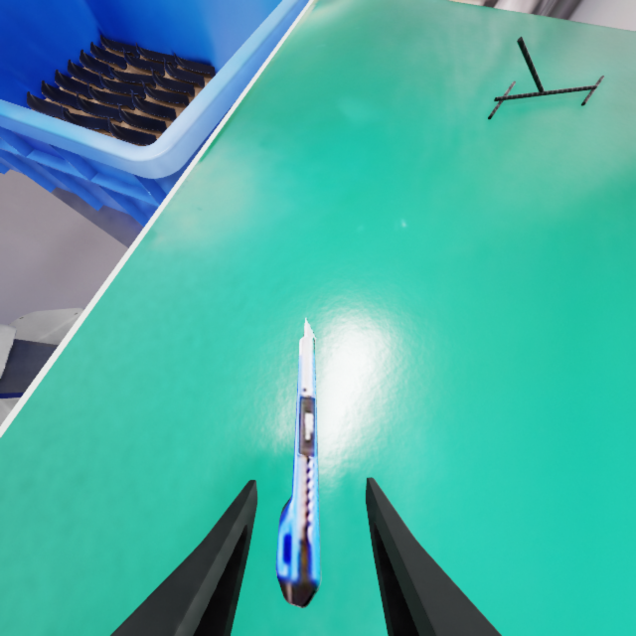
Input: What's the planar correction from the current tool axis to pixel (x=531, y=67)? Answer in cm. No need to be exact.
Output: 21 to the right; 29 up
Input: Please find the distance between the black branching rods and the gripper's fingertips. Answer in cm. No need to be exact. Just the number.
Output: 42
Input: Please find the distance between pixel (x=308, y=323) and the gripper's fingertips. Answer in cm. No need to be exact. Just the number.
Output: 9
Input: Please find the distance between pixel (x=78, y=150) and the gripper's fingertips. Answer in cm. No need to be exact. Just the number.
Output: 38
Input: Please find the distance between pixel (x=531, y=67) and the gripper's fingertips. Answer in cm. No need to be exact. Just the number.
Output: 40
